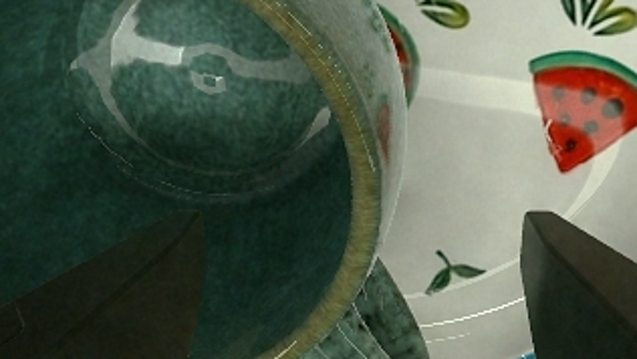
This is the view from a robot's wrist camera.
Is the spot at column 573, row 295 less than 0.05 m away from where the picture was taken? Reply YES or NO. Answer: NO
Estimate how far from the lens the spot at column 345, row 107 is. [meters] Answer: I'd say 0.121 m.
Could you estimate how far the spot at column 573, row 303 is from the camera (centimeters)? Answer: 8.9 cm.
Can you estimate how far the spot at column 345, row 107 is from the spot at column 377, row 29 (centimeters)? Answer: approx 2.7 cm
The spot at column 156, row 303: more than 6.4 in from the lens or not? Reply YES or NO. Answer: NO
